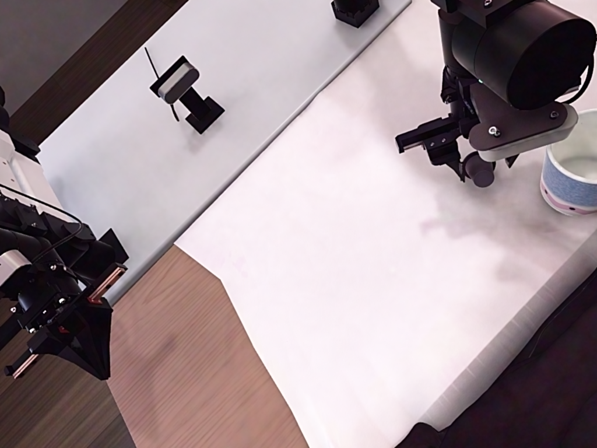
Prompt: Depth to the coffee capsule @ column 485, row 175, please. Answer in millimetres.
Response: 436mm

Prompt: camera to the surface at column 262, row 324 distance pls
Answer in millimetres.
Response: 510mm

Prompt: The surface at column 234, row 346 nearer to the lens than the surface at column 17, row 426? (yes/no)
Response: yes

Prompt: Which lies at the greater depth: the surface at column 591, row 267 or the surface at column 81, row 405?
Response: the surface at column 81, row 405

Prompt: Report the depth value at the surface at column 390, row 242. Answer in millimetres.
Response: 489mm

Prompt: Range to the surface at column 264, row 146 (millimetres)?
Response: 622mm

